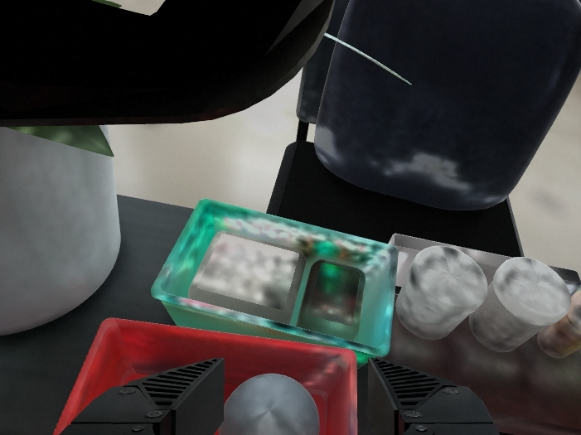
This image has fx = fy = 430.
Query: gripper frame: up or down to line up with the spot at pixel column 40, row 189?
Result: Up
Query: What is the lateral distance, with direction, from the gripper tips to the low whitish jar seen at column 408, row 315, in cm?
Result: 7.2 cm right
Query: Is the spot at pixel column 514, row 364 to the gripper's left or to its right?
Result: Right
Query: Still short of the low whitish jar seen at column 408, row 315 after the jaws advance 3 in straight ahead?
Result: Yes
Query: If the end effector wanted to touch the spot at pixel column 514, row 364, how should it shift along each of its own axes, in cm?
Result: 14.9 cm right / 1.6 cm down / 11.3 cm forward
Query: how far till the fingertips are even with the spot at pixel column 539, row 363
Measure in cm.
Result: 11.8 cm
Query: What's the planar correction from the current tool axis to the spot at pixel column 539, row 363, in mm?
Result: 169 mm right / 16 mm down
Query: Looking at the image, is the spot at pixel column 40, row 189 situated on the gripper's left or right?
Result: Left
